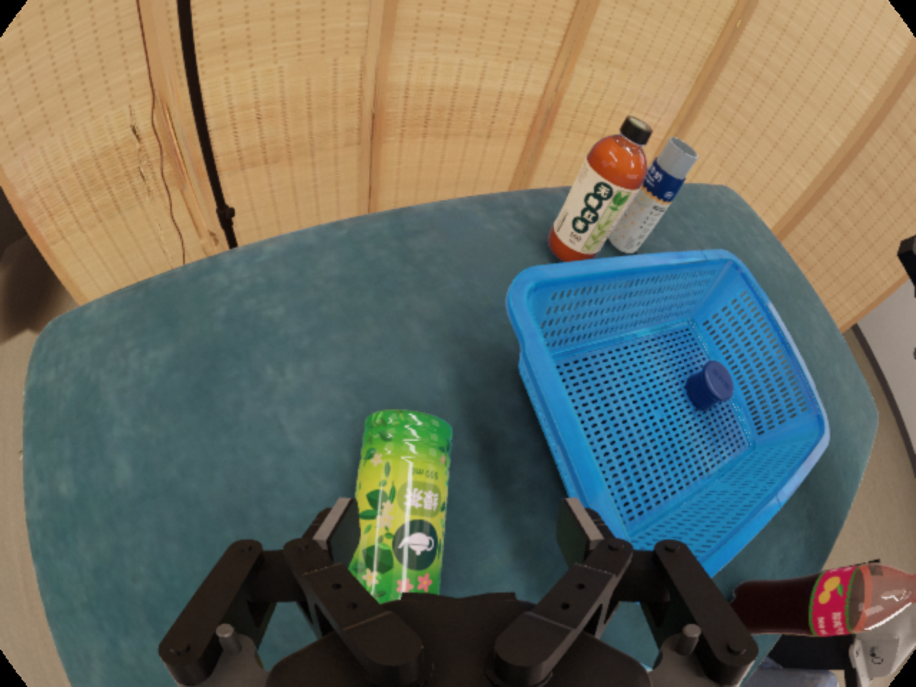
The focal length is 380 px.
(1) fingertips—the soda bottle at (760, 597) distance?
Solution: approximately 13.7 inches
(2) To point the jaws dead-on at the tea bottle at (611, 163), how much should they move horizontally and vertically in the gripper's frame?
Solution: 5.9 inches right; 9.4 inches up
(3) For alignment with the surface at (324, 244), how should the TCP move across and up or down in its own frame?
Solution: 5.9 inches left; 6.8 inches up
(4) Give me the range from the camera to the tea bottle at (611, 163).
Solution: approximately 12.6 inches
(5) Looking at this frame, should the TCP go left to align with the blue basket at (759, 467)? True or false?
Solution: false
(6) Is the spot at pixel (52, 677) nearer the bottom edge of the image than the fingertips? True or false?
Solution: true
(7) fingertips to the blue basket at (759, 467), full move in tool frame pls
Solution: 12.5 inches right; 2.6 inches down; 5.6 inches forward
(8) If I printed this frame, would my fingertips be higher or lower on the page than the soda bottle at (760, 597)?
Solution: higher
